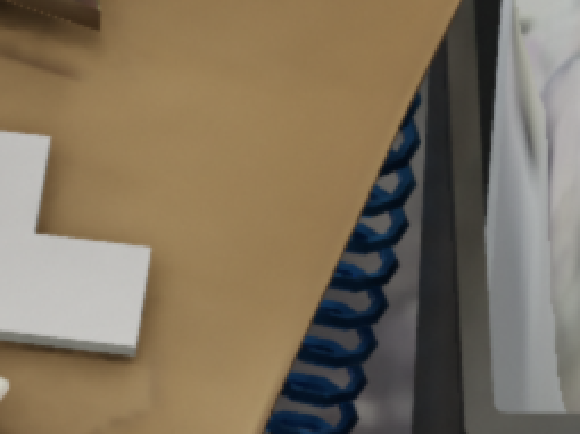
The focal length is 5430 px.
Query: From where this photo was taken, how far away is pixel (178,144)? Roughly is fine.
Result: Roughly 178 cm from the viewpoint.
Query: What's the distance from my viewpoint to pixel (108,80)? Roughly is fine.
Result: About 179 cm from the camera.
Query: Tell me how far into the scene pixel (212,7) sits, measured from the camera. Roughly is fine.
Result: Its depth is about 181 cm.
Query: For the log: distance between pixel (508,251) and pixel (512,310)? Roughly is fine.
Result: roughly 3 cm
